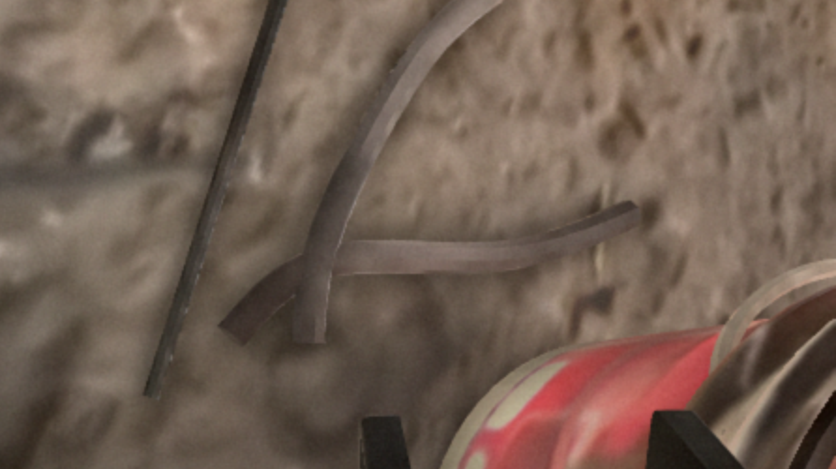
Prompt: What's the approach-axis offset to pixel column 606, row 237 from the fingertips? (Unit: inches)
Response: That'd be 9.0in.

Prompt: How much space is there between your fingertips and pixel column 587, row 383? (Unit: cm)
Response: The fingertips are 14.5cm from pixel column 587, row 383.

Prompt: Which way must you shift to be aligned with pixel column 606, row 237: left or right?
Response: Right for pixel column 606, row 237.

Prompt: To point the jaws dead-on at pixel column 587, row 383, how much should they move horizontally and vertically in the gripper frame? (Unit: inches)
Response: Move 2.0in to the right and 1.5in down.

